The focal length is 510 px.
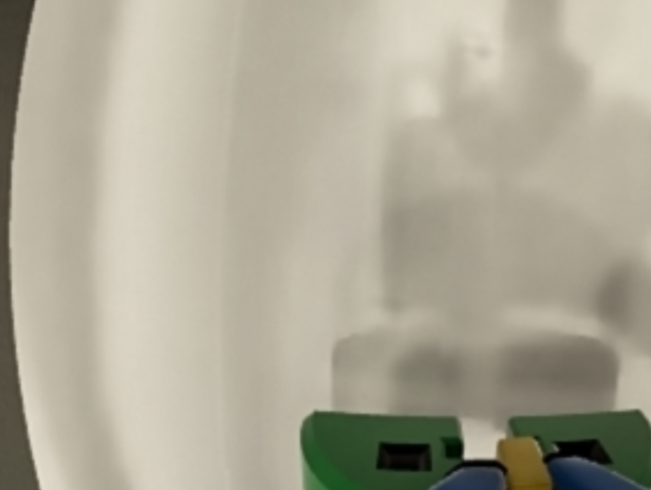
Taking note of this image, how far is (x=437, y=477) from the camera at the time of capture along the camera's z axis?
90mm

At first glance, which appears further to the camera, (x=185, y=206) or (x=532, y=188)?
(x=185, y=206)

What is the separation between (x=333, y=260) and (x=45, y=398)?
136 millimetres

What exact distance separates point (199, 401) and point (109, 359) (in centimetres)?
3.7

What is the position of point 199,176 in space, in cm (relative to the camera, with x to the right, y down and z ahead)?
(-3.9, -2.0, 15.3)

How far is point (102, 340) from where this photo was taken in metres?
0.168

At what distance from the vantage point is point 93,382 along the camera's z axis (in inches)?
6.76

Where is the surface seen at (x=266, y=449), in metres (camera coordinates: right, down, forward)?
(-0.021, 0.068, 0.159)

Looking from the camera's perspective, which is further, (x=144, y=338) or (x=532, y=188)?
(x=144, y=338)

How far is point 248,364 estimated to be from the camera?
0.156 m

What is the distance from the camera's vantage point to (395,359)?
0.146m

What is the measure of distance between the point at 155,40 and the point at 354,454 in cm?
13.6

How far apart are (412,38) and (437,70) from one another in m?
0.012

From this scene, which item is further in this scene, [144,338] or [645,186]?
[144,338]

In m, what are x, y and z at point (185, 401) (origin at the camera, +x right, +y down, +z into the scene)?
(-0.048, 0.053, 0.163)

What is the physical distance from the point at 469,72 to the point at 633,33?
0.053m

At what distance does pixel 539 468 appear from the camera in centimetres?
6.7

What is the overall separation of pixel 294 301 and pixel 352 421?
46 millimetres

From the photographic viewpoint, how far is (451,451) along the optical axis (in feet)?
0.340

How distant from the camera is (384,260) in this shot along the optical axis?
14.3 cm

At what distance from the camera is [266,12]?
14.3cm
